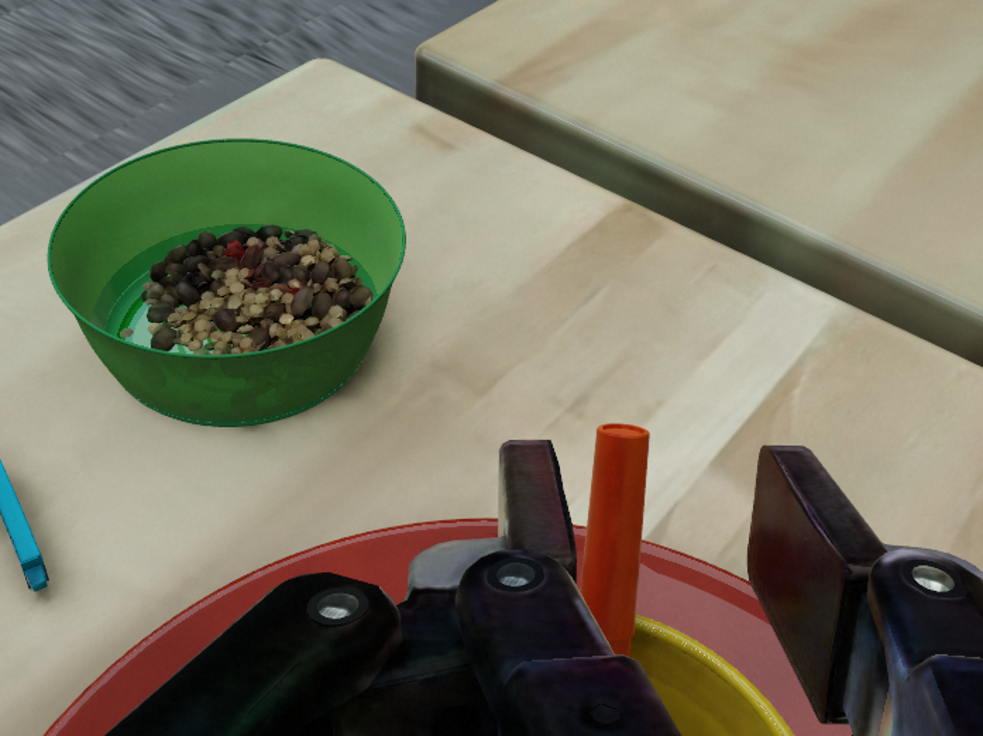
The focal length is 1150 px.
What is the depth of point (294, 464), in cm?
38.4
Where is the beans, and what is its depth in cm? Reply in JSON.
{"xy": [193, 284], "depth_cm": 42.9}
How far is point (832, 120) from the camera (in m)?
0.56
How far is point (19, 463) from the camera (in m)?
0.38
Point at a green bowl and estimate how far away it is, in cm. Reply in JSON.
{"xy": [196, 182], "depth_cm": 43.8}
